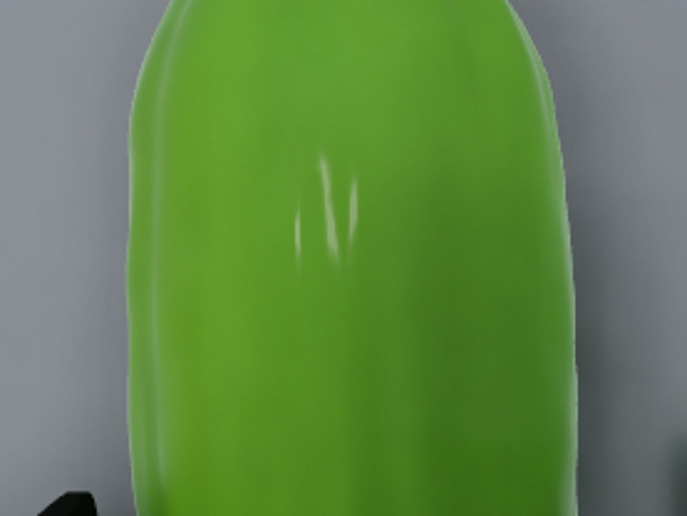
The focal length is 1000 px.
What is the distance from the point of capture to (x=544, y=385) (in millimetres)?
97

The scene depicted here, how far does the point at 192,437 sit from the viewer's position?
9.3 cm

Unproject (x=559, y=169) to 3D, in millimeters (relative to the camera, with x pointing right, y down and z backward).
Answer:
(22, -9, -101)

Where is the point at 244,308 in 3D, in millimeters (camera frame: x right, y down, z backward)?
(-9, 4, -89)

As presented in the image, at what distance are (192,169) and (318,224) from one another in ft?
0.043

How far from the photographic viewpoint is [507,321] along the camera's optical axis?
0.093 m

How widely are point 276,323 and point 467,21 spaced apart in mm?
34

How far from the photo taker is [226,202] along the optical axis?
0.292 ft

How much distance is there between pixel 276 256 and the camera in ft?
0.288

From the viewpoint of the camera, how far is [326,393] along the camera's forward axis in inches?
3.46

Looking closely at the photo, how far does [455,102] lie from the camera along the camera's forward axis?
90 millimetres

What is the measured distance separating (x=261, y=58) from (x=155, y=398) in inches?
1.37

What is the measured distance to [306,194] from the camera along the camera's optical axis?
8.7 cm

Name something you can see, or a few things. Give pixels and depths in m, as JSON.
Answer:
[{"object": "green elongated vegetable", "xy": [403, 142], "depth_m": 0.088}]
